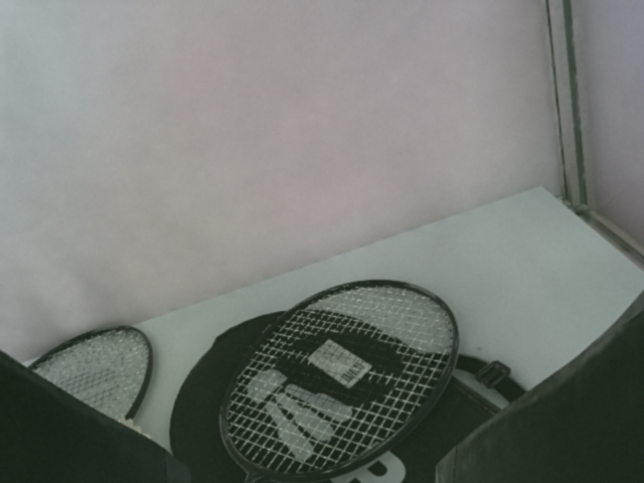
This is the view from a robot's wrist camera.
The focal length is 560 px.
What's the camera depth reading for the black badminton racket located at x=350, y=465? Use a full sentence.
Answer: The black badminton racket located at x=350, y=465 sits 415 mm from the camera.
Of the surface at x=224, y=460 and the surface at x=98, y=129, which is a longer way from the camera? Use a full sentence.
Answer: Of the surface at x=224, y=460 and the surface at x=98, y=129, the one farther from the camera is the surface at x=98, y=129.
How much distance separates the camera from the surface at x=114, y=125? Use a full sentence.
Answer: Relative to the camera, the surface at x=114, y=125 sits at a depth of 617 mm.
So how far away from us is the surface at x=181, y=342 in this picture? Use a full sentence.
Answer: The surface at x=181, y=342 has a depth from the camera of 664 mm.
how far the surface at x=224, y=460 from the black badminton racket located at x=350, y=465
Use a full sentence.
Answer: The distance separating the surface at x=224, y=460 and the black badminton racket located at x=350, y=465 is roughly 119 mm.
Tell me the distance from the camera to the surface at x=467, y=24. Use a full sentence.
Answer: Measured from the camera, the surface at x=467, y=24 is 618 mm away.
